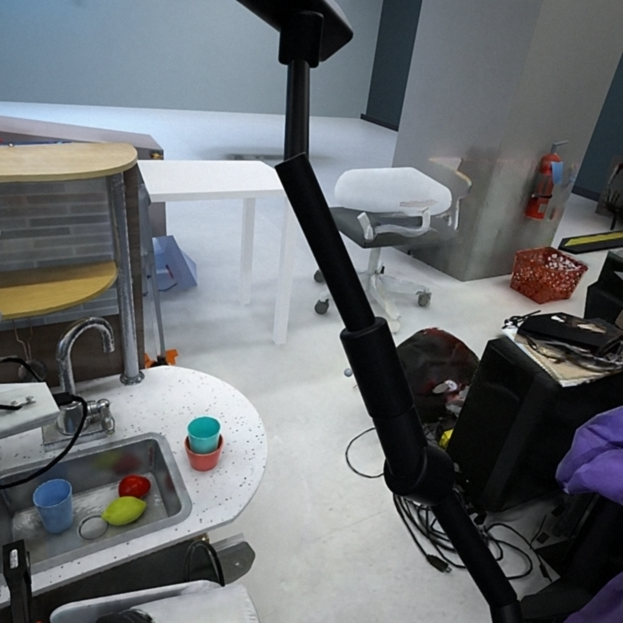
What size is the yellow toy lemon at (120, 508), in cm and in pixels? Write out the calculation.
True span ≈ 4.3 cm
Edges: (112, 502), (135, 519)
Span in the image = sqrt((135 - 112)^2 + (519 - 502)^2) = 29 px
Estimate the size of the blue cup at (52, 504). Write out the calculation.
True span ≈ 7.6 cm
Edges: (51, 480), (54, 534)
Span in the image = sqrt((54 - 51)^2 + (534 - 480)^2) = 54 px
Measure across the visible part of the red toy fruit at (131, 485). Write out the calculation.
True span ≈ 4.7 cm
Edges: (118, 485), (150, 487)
Span in the image = sqrt((150 - 118)^2 + (487 - 485)^2) = 32 px
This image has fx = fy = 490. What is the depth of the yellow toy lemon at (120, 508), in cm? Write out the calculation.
Distance from the camera = focal length * true span / span in the image = 490 * 4.3 / 29 = 72.7 cm
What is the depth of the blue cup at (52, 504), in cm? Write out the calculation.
Distance from the camera = focal length * true span / span in the image = 490 * 7.6 / 54 = 69.0 cm
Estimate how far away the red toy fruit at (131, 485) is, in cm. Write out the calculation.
Distance from the camera = focal length * true span / span in the image = 490 * 4.7 / 32 = 72.0 cm
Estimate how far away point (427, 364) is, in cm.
162.4
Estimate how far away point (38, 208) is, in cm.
70.9
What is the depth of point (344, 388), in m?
1.885
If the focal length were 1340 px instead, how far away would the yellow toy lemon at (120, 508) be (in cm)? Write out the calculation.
Distance from the camera = focal length * true span / span in the image = 1340 * 4.3 / 29 = 198.7 cm
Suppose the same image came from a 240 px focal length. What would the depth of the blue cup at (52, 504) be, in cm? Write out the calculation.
Distance from the camera = focal length * true span / span in the image = 240 * 7.6 / 54 = 33.8 cm
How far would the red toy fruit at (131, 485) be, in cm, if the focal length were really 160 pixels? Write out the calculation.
Distance from the camera = focal length * true span / span in the image = 160 * 4.7 / 32 = 23.5 cm
